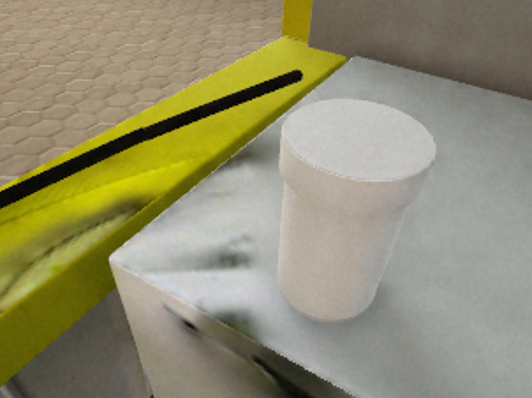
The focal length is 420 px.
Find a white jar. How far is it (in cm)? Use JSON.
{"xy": [333, 256], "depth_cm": 13.9}
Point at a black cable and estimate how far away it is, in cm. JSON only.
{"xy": [110, 148], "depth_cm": 22.8}
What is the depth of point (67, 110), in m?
2.093
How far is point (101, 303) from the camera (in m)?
0.331
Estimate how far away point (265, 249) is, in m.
0.194
